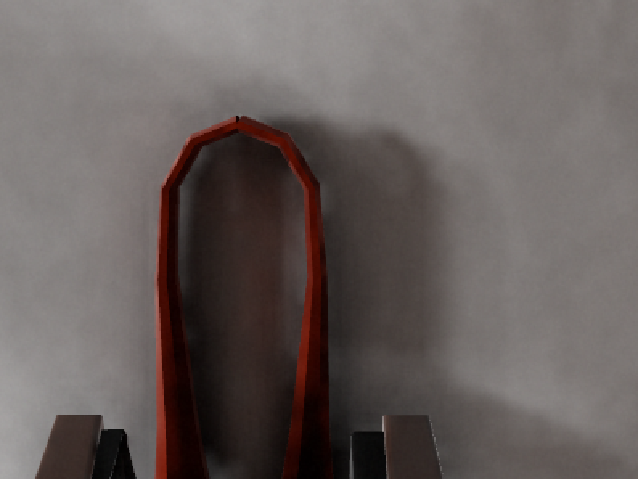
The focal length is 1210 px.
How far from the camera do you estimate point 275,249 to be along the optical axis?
128mm

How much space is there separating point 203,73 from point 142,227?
17mm

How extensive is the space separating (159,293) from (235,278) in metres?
0.011

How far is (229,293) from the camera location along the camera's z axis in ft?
0.423

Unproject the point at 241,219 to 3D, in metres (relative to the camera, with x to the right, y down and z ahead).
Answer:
(-0.008, -0.002, 0.128)

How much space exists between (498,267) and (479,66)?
0.021 m

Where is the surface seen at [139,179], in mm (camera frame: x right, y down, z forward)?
(-19, -6, 127)

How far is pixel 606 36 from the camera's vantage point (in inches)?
4.96

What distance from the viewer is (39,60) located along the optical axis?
0.413 ft

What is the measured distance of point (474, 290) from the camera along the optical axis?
0.129m

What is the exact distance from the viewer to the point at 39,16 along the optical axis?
0.125 meters

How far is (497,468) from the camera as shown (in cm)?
13.1

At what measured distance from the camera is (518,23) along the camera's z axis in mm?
126

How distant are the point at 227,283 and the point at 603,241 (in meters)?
0.040

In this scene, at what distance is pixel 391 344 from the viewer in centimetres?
13.0

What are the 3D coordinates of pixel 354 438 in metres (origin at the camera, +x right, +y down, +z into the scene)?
(0.003, 0.018, 0.110)

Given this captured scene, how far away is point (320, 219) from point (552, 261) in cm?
2.6

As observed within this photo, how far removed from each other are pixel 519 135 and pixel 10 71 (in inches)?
2.10
